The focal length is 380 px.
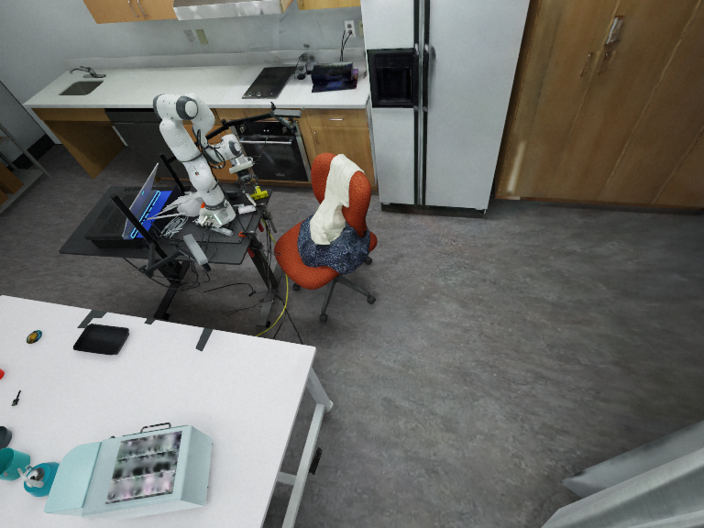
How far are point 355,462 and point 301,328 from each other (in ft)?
3.009

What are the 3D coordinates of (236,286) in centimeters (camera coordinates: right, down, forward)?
(-88.6, 17.3, 290.4)

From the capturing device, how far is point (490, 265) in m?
2.709

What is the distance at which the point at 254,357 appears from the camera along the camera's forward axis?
5.389 ft

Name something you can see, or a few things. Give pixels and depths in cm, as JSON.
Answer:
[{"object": "cream white cloth", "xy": [322, 232], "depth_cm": 218.7}, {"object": "orange chair", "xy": [297, 272], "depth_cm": 229.0}, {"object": "rectangular panel", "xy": [148, 476], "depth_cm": 120.3}, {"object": "dark blue speckled cloth", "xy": [339, 251], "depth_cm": 216.5}, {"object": "refrigerator door", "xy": [458, 29], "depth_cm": 197.6}]

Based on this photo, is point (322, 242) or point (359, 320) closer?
point (322, 242)

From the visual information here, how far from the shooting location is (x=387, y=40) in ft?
6.899

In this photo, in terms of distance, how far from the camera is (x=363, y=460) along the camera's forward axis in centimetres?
204.8

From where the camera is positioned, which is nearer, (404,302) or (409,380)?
(409,380)

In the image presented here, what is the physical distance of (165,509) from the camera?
124.6 centimetres

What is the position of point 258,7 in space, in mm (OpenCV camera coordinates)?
(-573, -1563, 2301)

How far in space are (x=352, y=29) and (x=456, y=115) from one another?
3.785ft

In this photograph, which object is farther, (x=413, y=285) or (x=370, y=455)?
(x=413, y=285)

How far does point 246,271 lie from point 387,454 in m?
1.695

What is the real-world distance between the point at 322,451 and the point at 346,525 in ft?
1.214

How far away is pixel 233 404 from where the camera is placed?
152.4 cm

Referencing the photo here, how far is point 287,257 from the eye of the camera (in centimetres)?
237.4

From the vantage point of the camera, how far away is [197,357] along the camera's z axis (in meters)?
1.679
